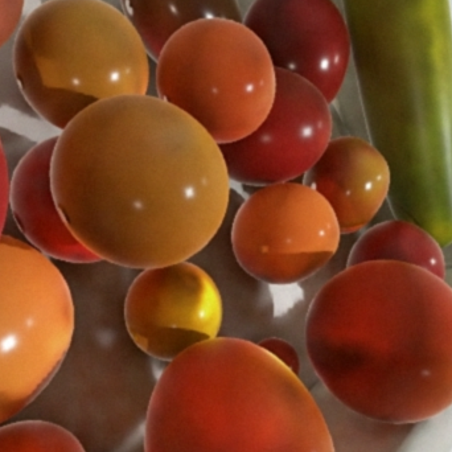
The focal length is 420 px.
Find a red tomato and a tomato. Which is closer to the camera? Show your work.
Red tomato: pixel (224, 416), depth: about 13.5 cm
Tomato: pixel (234, 87), depth: about 17.4 cm
Compare the depths: 13.5 < 17.4
Closer to the camera: red tomato
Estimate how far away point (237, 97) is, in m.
0.177
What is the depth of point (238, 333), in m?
0.253
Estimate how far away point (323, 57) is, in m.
0.264
